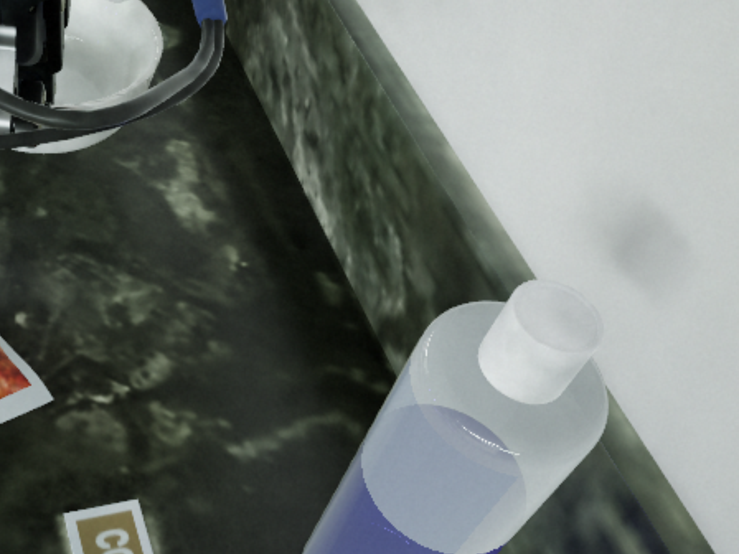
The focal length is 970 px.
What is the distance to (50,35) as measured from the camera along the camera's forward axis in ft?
1.134

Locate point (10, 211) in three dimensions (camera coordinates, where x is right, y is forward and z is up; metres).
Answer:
(-0.182, 0.472, 0.034)

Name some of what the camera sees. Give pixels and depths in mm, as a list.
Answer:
- clear bottle (419, 464): 292 mm

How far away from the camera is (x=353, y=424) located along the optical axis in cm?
45.0

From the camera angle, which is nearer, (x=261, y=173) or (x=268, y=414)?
(x=268, y=414)

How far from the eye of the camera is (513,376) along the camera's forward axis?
275mm

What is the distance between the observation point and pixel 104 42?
0.503 meters

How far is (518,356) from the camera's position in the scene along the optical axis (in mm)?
270

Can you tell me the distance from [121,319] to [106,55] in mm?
151

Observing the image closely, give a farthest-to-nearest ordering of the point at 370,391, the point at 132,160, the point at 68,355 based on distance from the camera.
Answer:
the point at 132,160, the point at 370,391, the point at 68,355

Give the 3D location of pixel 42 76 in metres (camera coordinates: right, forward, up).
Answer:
(-0.129, 0.370, 0.080)

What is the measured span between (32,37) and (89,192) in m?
0.186

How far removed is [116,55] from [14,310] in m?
0.153

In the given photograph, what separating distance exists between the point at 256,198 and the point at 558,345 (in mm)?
291

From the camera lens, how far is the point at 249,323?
0.470m

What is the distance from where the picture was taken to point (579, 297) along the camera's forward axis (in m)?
0.280

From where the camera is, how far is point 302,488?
0.419 m
